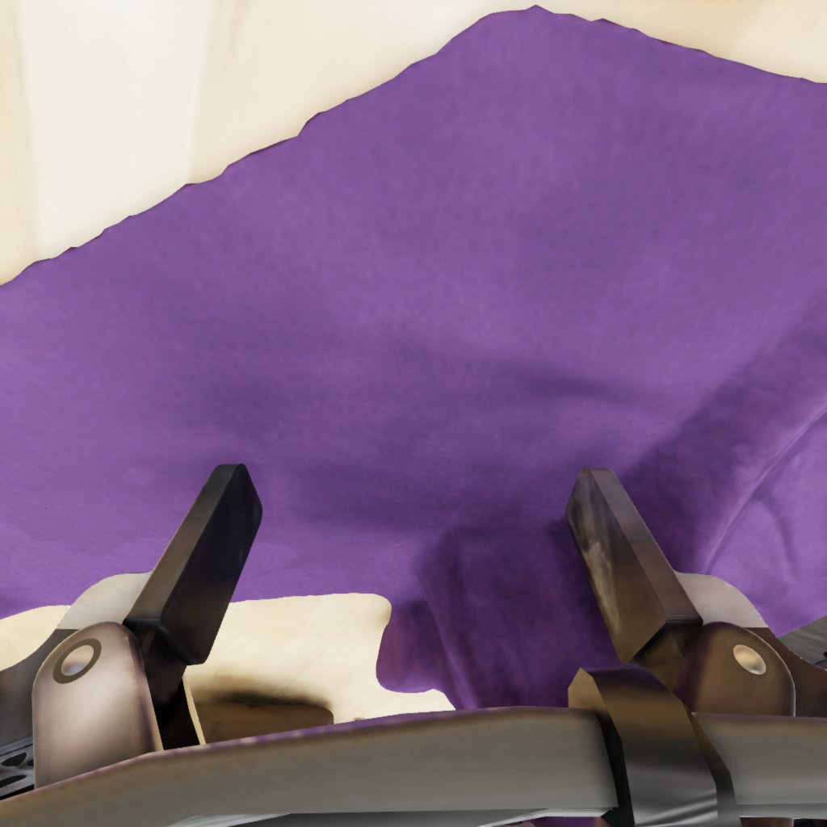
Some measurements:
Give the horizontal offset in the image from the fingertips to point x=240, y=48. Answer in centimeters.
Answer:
From here, 2.9 cm to the left.
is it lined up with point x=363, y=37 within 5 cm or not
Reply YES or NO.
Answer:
NO
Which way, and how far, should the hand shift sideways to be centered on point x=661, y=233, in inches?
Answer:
For point x=661, y=233: 2.0 in to the right.
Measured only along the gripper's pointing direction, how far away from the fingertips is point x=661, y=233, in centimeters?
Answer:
Still 0.5 cm.
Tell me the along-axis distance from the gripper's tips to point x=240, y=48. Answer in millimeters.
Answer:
Close to 7 mm.
